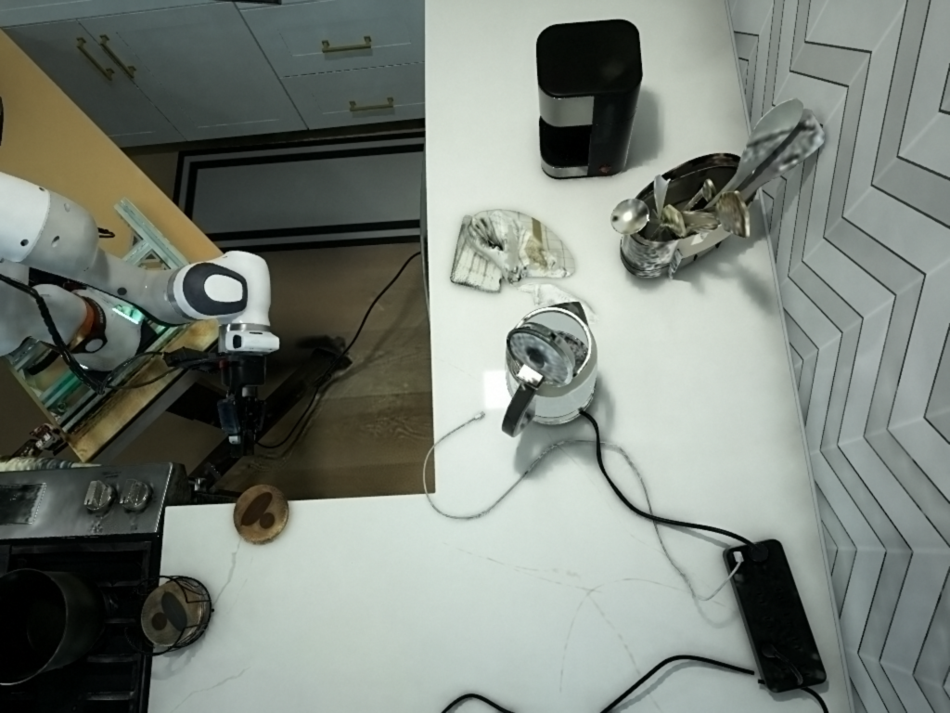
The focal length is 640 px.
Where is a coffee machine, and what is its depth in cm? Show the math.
Pixel: (580, 117)
Edges: (587, 21), (593, 177)
Size in the image = sqrt((593 - 587)^2 + (177 - 21)^2) = 156 px
True size ≈ 28.0 cm
Distance = focal length * true size / size in the image = 640 * 28.0 / 156 = 114.9 cm
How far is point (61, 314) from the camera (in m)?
1.232
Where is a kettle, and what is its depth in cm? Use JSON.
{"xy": [563, 367], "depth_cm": 87.1}
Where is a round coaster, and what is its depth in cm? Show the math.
Pixel: (254, 507)
Edges: (240, 534), (281, 493)
Size in the image = sqrt((281 - 240)^2 + (534 - 493)^2) = 58 px
True size ≈ 10.1 cm
Distance = focal length * true size / size in the image = 640 * 10.1 / 58 = 111.4 cm
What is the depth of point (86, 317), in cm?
129.5
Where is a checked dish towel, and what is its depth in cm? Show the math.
Pixel: (497, 235)
Edges: (484, 210), (550, 276)
Size in the image = sqrt((550 - 484)^2 + (276 - 210)^2) = 93 px
True size ≈ 18.0 cm
Distance = focal length * true size / size in the image = 640 * 18.0 / 93 = 123.9 cm
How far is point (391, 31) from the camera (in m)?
1.881
